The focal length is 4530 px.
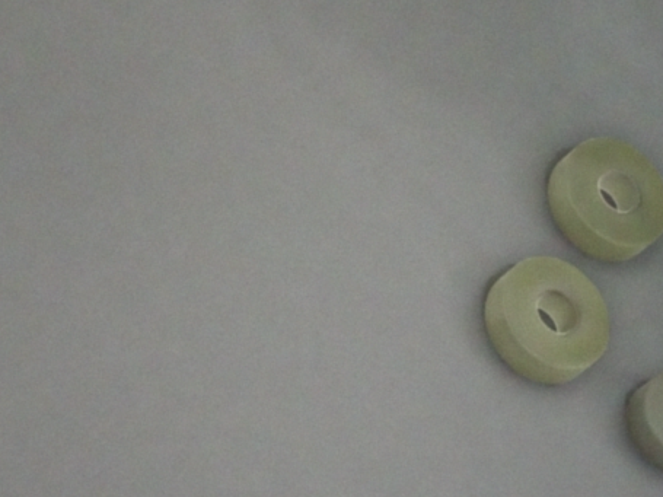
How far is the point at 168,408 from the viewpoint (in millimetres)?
2035

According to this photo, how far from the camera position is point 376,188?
2149mm

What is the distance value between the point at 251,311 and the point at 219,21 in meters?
0.152

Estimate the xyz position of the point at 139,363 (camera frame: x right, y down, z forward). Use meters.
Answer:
(-0.087, 0.052, 2.038)

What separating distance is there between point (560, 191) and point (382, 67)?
0.105 metres

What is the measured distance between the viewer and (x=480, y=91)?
2207 mm

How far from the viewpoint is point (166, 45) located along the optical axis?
6.972 feet

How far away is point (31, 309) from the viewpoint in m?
2.023

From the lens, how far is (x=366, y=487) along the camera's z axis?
2.070m

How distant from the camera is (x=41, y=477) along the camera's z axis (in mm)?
1987

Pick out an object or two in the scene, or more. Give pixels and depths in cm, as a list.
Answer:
- large yellow ring [548,287]: 214.8 cm

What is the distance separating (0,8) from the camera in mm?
2088

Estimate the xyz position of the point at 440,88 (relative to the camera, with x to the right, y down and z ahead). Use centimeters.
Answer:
(5.3, -7.8, 219.5)

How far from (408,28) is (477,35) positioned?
0.039m
